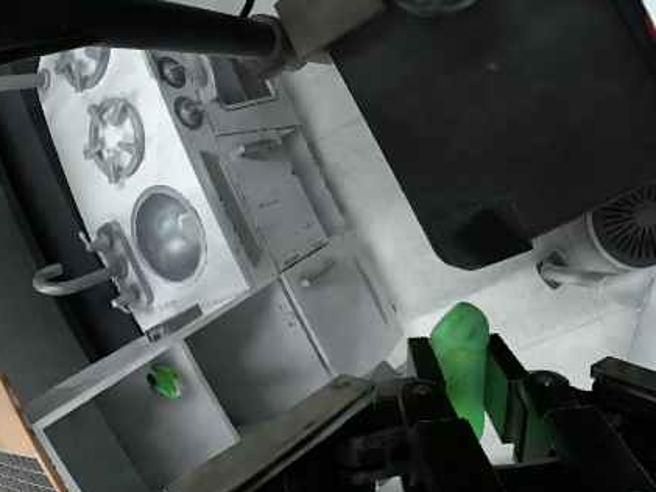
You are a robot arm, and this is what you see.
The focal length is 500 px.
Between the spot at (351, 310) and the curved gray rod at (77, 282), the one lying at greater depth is the spot at (351, 310).
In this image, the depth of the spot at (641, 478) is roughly 0.069 meters.
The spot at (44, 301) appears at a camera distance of 0.833 meters.
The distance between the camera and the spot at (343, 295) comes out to 0.938 meters.
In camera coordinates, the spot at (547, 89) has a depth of 0.216 meters.
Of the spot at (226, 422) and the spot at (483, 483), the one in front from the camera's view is the spot at (483, 483).
